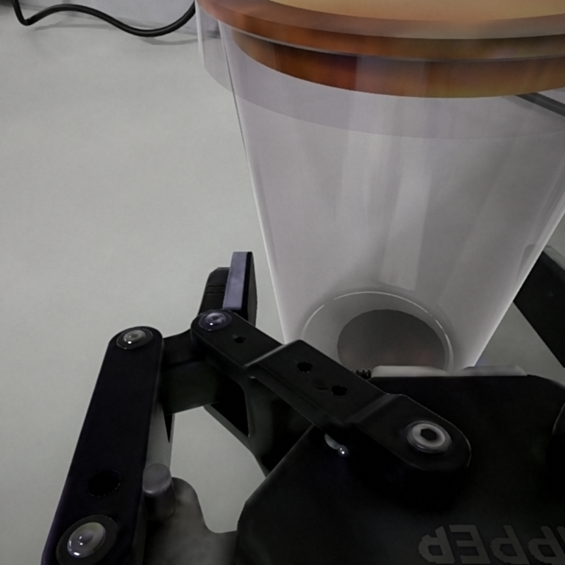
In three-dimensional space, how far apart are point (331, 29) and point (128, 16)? ~0.548 m
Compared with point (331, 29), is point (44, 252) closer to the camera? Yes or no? no
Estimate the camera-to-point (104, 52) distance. Point (104, 52) sits about 0.460 m away.
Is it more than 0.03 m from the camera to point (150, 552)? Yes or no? yes
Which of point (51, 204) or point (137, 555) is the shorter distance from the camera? Point (137, 555), I think.
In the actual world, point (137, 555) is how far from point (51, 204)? About 0.258 m.
